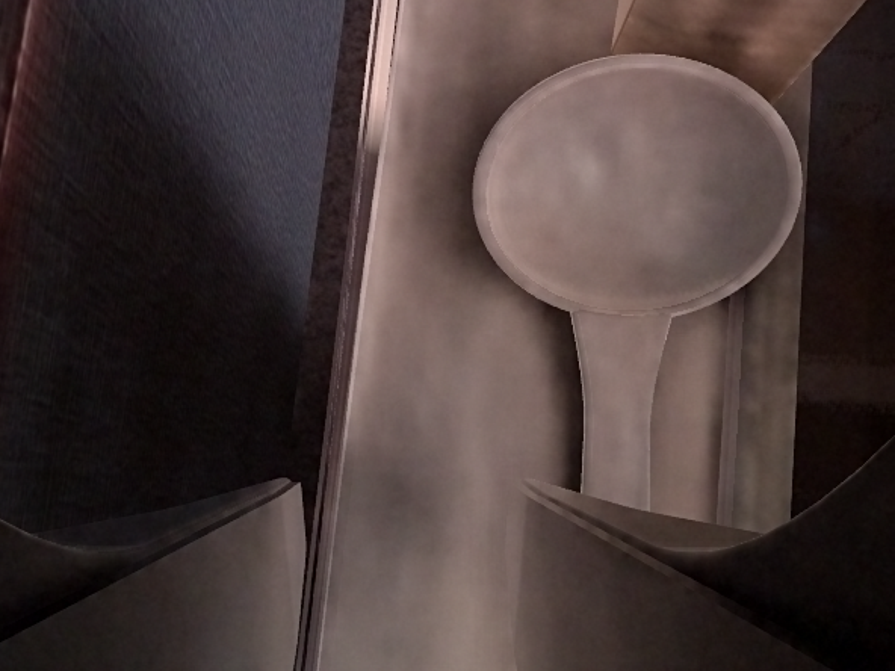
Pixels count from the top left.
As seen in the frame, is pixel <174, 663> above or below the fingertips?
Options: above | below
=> below
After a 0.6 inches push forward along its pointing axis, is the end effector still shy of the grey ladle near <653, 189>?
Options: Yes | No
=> Yes
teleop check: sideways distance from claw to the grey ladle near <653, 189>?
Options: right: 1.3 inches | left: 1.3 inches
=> right: 1.3 inches
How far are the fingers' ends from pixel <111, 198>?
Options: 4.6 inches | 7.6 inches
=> 7.6 inches
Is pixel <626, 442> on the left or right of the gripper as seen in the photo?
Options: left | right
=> right
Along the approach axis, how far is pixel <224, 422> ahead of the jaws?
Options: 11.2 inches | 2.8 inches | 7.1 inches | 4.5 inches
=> 11.2 inches
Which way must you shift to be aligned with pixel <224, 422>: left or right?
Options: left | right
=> left
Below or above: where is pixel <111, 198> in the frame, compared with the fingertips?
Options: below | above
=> above
